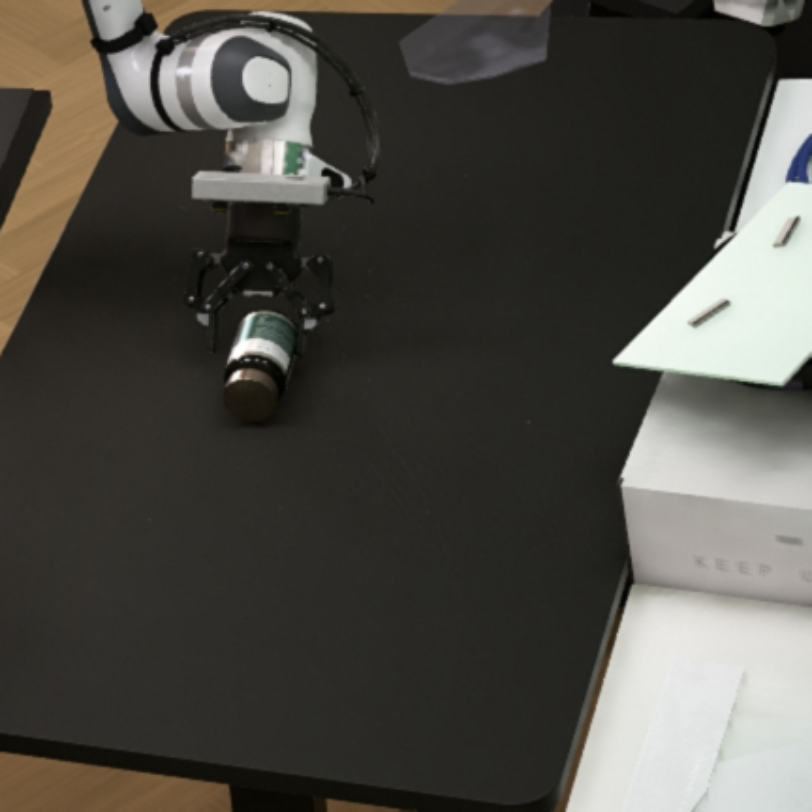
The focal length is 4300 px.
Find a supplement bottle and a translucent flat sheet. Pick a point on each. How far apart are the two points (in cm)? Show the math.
Supplement bottle: at (277, 335), depth ≈ 432.7 cm
Translucent flat sheet: at (468, 55), depth ≈ 478.2 cm
Difference across the image ≈ 39.5 cm
Depth difference = 478.2 - 432.7 = 45.5 cm
Distance = sqrt(difference across the image^2 + depth difference^2) = sqrt(39.5^2 + 45.5^2) = 60.3 cm
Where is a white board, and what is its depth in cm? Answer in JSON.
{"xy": [749, 305], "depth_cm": 409.3}
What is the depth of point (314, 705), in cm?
395.9
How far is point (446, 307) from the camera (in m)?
4.435
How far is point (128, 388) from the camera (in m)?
4.382
